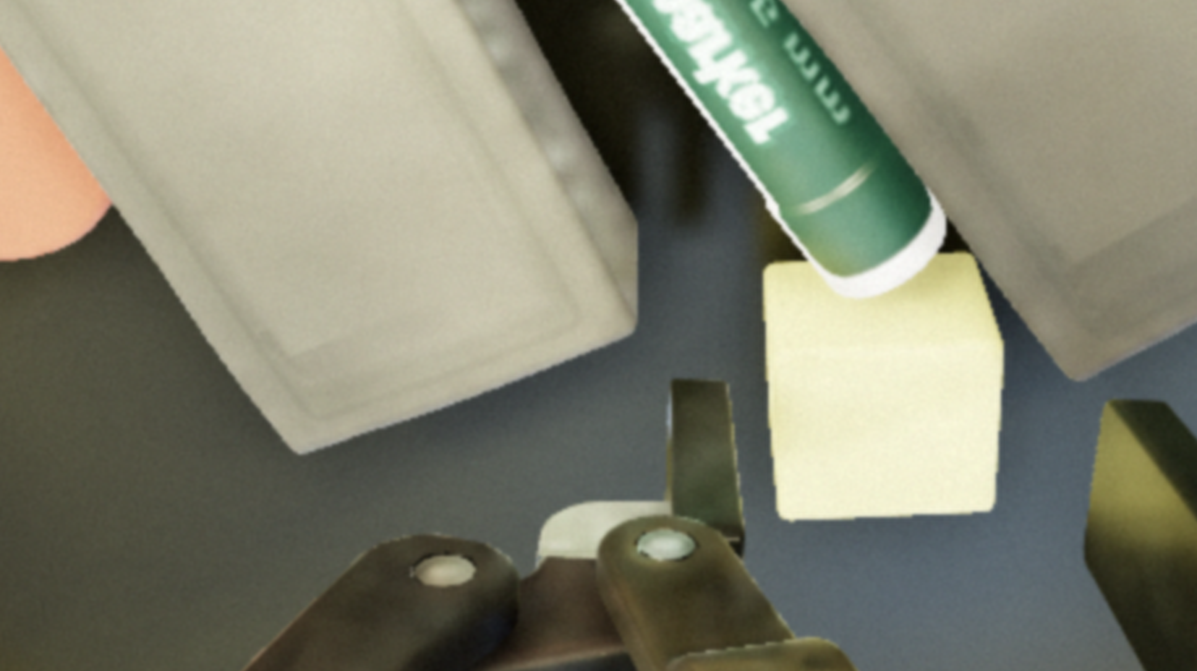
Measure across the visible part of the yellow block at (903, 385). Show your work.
Physical span ≈ 2.8 cm
Edge pixels: (768, 391), (1000, 381)
Span in the image = √((1000 − 768)² + (391 − 381)²) = 232 px
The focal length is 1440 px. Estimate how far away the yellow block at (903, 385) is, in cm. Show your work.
Distance = focal length × physical span ÷ span in the image = 1440 × 2.8 ÷ 232 = 17.4 cm
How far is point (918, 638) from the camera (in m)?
0.231
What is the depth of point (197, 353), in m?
0.206
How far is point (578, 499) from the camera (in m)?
0.218
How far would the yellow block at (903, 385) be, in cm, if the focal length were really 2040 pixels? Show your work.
Distance = focal length × physical span ÷ span in the image = 2040 × 2.8 ÷ 232 = 24.6 cm
